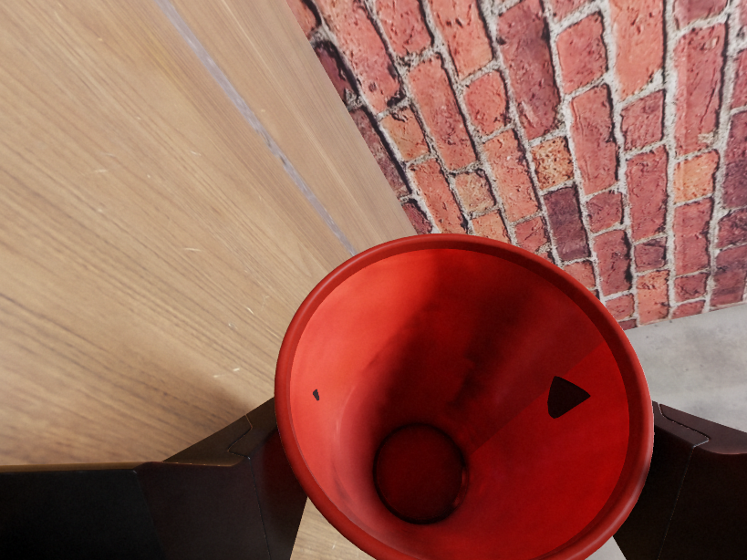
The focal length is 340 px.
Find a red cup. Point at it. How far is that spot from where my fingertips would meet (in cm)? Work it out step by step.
Where the fingertips would meet: pixel (429, 385), depth ≈ 11.2 cm
Red cup: pixel (447, 417), depth ≈ 17.9 cm
Ahead = object depth - fingertip depth = 17.9 - 11.2 = 6.7 cm
Right of the fingertips ≈ 1.9 cm
Down from the fingertips ≈ 3.1 cm
Total distance = sqrt(ahead^2 + right^2 + down^2) = sqrt(6.7^2 + 1.9^2 + 3.1^2) = 7.6 cm
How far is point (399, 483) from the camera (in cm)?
17.9
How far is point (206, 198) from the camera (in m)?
0.280
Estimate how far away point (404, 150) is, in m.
0.633
